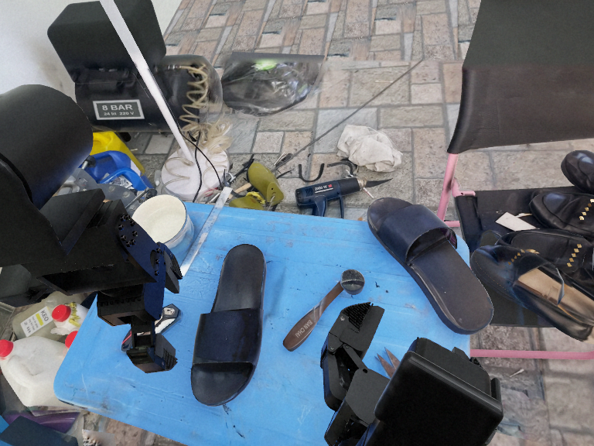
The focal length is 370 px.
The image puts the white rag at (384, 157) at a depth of 1.393 metres.
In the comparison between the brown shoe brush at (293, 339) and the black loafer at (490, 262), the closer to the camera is the brown shoe brush.
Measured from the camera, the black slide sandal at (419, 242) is 0.687 metres away.
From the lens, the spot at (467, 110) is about 0.857 metres away.
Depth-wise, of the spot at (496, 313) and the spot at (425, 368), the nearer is the spot at (425, 368).
